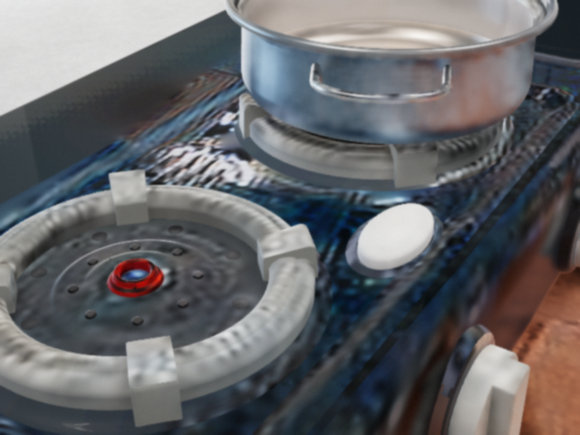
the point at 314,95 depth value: 9.0 inches.
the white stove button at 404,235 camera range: 8.4 inches.
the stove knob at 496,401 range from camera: 7.5 inches.
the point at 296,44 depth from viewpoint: 8.6 inches.
